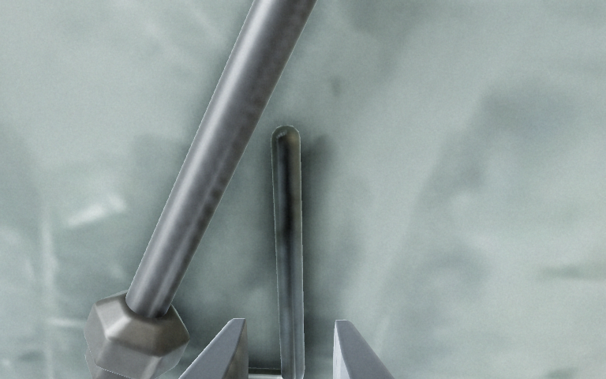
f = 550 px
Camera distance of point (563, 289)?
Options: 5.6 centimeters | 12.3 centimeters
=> 12.3 centimeters
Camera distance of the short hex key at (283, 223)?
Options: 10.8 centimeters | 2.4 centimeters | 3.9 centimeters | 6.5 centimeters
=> 10.8 centimeters
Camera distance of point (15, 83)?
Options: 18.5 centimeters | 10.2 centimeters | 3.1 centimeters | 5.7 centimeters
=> 10.2 centimeters
